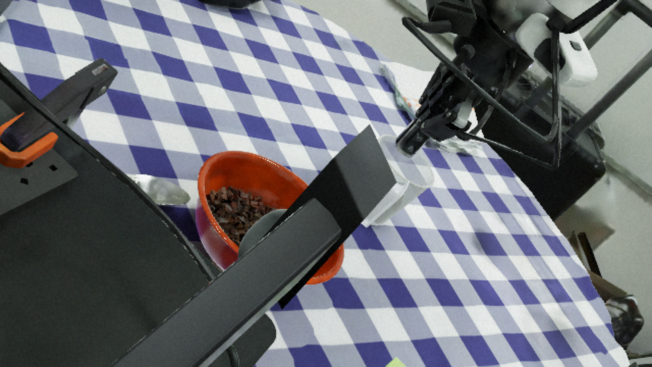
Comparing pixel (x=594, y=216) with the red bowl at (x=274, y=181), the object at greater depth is pixel (x=594, y=216).
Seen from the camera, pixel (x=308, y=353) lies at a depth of 754 millimeters.
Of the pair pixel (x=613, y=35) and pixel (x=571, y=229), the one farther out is pixel (x=571, y=229).
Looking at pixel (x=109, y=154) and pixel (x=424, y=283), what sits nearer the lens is pixel (x=109, y=154).
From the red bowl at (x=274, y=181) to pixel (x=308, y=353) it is 184 millimeters.
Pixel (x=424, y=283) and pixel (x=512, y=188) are 416 millimeters apart.
